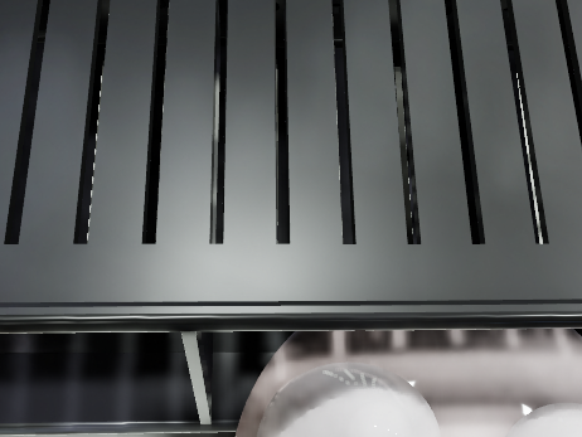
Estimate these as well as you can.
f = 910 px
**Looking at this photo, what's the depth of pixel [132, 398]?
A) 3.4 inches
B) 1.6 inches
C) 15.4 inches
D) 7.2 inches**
D

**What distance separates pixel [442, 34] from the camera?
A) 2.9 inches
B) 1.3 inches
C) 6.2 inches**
C

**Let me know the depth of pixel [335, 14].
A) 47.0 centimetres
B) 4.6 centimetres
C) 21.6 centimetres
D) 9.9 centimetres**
C

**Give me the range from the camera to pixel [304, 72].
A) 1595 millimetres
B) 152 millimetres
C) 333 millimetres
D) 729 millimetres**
B

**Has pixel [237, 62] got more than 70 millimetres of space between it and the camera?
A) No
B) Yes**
B

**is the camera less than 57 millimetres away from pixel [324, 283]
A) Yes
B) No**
B

